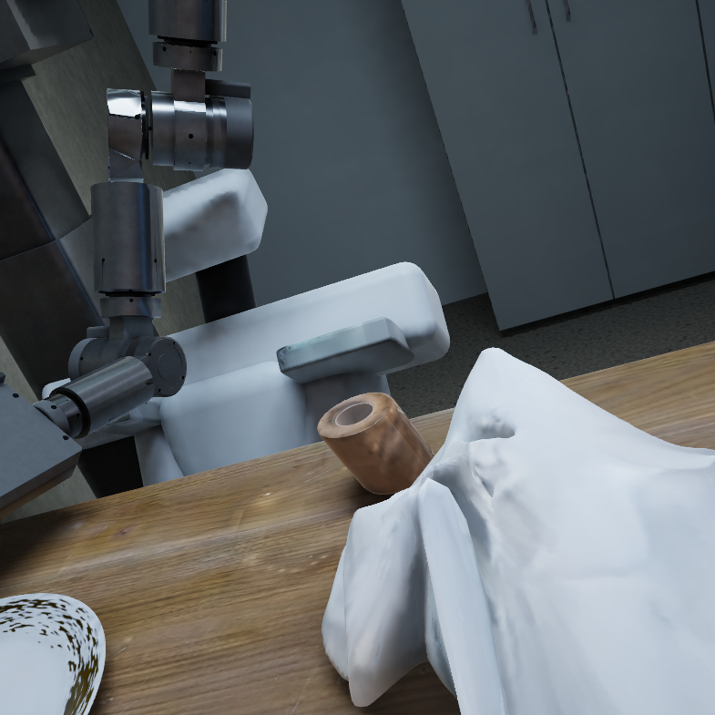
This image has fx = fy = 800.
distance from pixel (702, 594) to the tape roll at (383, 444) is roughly 25.5 cm
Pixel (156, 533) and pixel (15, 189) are 52.2 cm apart.
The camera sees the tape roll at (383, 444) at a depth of 53.2 cm.
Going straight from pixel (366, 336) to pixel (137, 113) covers 32.3 cm.
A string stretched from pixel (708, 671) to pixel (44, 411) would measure 56.8 cm.
